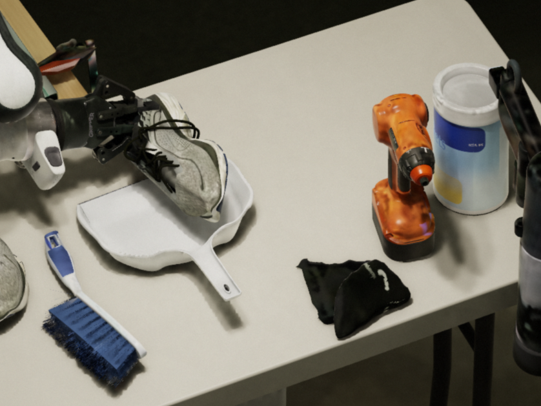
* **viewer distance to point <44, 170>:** 3.49 m
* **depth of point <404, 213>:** 3.50 m
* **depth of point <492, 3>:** 5.17 m
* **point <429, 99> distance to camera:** 3.76 m
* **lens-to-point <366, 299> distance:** 3.44 m
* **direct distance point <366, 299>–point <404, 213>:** 0.15 m
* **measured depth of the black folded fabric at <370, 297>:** 3.45 m
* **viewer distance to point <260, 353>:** 3.42 m
